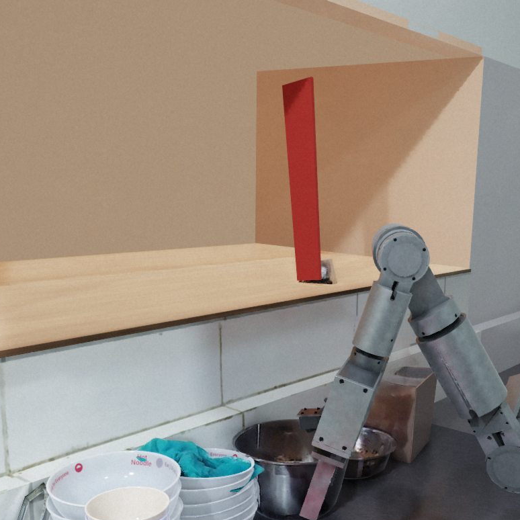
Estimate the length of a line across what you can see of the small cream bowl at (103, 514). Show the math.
Physical size ~ 9.1 cm
Opposite edges: (85, 513), (169, 503)
Size in the image = sqrt((169 - 85)**2 + (513 - 503)**2) = 85 px
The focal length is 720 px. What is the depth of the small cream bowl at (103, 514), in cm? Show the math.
Depth = focal length * physical size / size in the image = 720 * 9.1 / 85 = 77.1 cm
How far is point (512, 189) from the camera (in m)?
2.201
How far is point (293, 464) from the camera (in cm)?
113.1
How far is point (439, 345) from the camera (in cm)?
84.6
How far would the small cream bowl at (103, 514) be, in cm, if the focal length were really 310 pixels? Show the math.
Depth = focal length * physical size / size in the image = 310 * 9.1 / 85 = 33.2 cm
